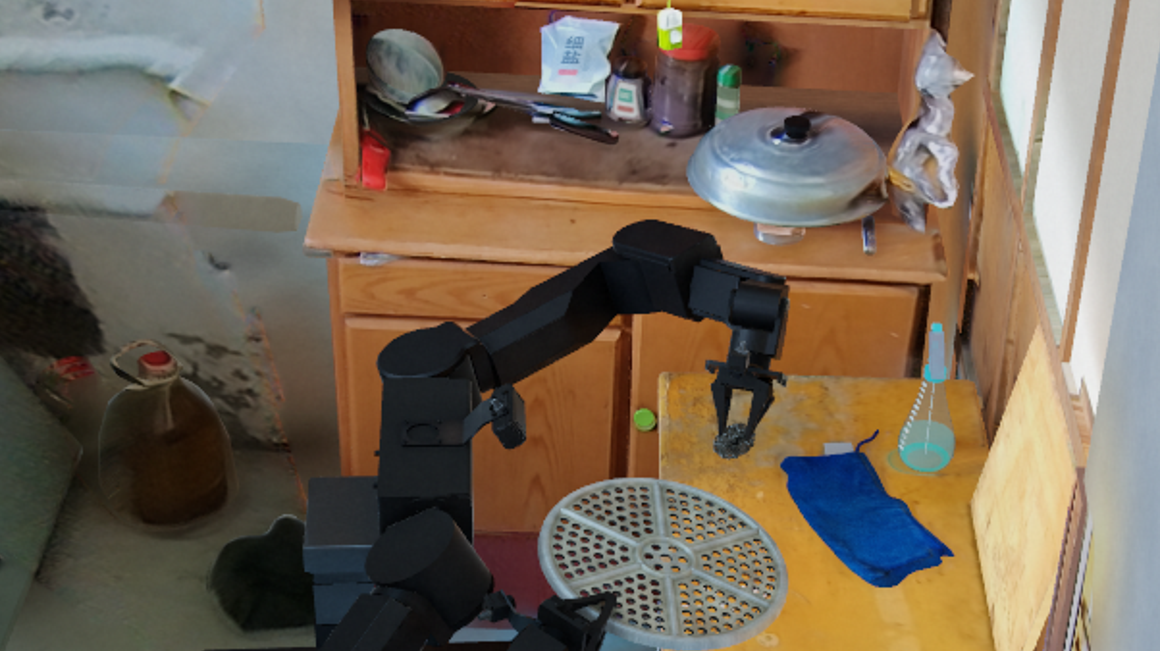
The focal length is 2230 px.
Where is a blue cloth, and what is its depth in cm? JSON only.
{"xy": [850, 534], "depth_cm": 296.1}
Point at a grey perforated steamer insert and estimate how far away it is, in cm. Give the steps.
Position in the image: (634, 555)
Edge pixels: (543, 524), (784, 604)
Size in pixels = sqrt((784 - 543)^2 + (604 - 524)^2) = 254 px
Actual size: about 30.6 cm
Depth = focal length * actual size / size in pixels = 2230 * 30.6 / 254 = 268.7 cm
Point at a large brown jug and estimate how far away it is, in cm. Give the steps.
Position in the image: (170, 438)
Edge pixels: (140, 339), (177, 523)
Size in pixels = sqrt((177 - 140)^2 + (523 - 339)^2) = 188 px
Actual size: about 32.7 cm
Depth = focal length * actual size / size in pixels = 2230 * 32.7 / 188 = 387.9 cm
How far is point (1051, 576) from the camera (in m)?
2.637
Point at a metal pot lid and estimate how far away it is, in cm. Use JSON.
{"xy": [760, 170], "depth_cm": 340.5}
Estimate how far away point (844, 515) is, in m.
2.997
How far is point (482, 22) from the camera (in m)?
3.665
